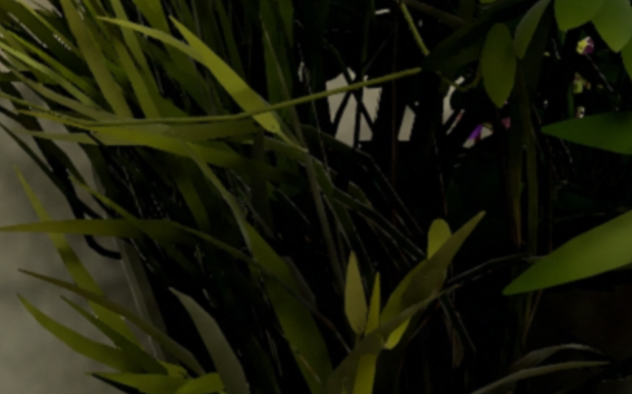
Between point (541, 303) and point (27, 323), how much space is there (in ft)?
0.583

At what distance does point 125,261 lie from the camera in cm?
28.6

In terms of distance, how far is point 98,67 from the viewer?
17.7cm

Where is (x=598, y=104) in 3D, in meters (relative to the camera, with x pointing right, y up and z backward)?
(0.087, 0.028, -0.291)

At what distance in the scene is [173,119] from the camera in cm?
11.3

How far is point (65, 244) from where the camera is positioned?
185mm

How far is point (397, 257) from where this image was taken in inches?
6.97

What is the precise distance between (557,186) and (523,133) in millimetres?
89

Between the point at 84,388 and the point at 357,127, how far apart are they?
0.539 ft

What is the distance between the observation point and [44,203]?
13.91 inches

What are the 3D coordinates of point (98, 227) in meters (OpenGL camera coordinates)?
(-0.039, -0.006, -0.176)

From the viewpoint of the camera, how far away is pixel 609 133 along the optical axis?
124 mm

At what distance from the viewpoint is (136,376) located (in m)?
0.175

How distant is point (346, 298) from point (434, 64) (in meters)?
0.042

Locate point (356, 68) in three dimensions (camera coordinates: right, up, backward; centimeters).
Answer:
(1.0, 3.0, -23.0)

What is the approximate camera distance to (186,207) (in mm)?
168

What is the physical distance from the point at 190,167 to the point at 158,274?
8.9 cm
